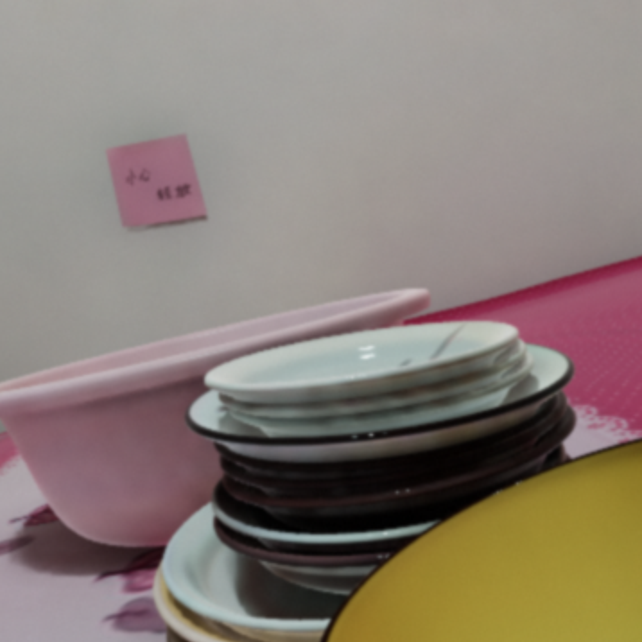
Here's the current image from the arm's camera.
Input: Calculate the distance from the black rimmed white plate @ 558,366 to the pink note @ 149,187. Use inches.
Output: The segment joining the black rimmed white plate @ 558,366 and the pink note @ 149,187 has a length of 38.9in.
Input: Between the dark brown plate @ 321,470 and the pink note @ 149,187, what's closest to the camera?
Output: Between the pink note @ 149,187 and the dark brown plate @ 321,470, the nearer to the camera turns out to be the dark brown plate.
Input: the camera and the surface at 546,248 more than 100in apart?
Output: Nope
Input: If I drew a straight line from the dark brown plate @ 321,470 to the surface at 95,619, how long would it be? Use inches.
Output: The actual distance between the dark brown plate @ 321,470 and the surface at 95,619 is close to 7.4in.
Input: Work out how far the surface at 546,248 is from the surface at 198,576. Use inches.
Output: Measured in 3D, the distance from the surface at 546,248 to the surface at 198,576 is 44.0in.
